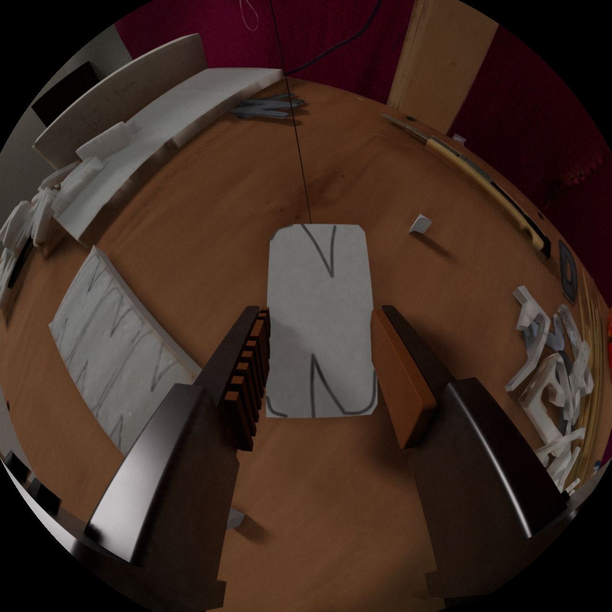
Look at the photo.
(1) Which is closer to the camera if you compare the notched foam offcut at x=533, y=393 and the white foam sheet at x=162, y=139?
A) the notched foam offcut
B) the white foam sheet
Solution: A
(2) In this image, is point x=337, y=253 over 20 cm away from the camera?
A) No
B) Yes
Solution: A
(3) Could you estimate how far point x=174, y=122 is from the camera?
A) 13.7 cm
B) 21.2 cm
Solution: A
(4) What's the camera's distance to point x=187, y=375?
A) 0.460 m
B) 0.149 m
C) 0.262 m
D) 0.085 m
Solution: D
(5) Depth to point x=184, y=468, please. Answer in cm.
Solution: 2.1 cm
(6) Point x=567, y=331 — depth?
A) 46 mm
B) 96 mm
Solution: B
